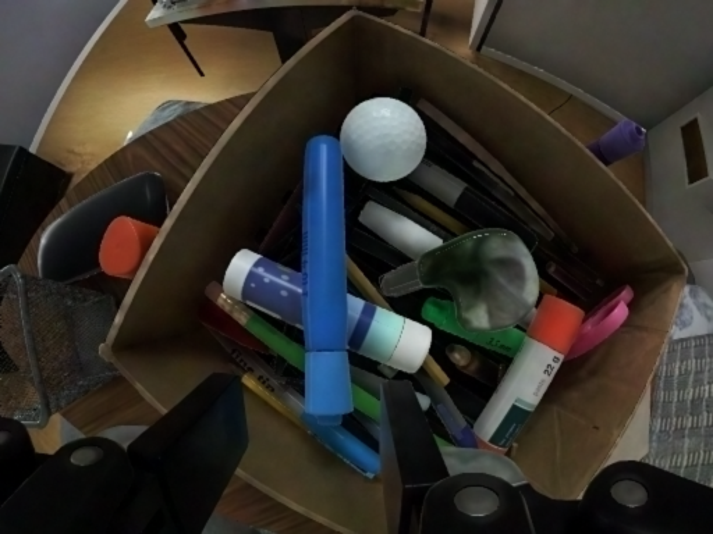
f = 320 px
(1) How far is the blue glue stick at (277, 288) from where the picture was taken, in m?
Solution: 0.131 metres
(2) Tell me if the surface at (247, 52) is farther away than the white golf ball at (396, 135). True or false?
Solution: true
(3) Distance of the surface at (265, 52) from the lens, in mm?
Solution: 1275 millimetres
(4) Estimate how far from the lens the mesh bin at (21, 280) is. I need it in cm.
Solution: 11.0 centimetres
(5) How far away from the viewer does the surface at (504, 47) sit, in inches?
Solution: 46.7 inches
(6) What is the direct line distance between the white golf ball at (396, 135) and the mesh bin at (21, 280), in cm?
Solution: 21.8 centimetres
